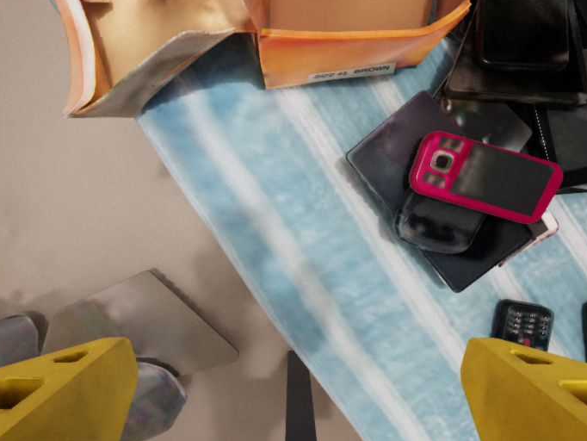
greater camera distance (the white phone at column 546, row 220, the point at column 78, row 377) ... the white phone at column 546, row 220
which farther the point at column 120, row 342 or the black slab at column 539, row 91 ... the black slab at column 539, row 91
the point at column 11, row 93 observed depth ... 81.5cm
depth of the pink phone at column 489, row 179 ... 29.3cm
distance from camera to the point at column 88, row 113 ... 30.5cm
